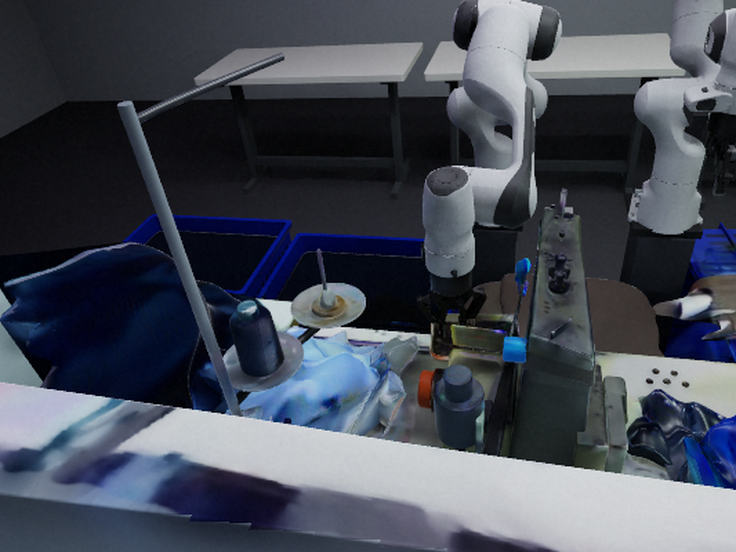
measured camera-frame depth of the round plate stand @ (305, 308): 100.8 centimetres
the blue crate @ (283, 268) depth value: 222.6 centimetres
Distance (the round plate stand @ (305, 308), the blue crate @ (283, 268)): 124.1 centimetres
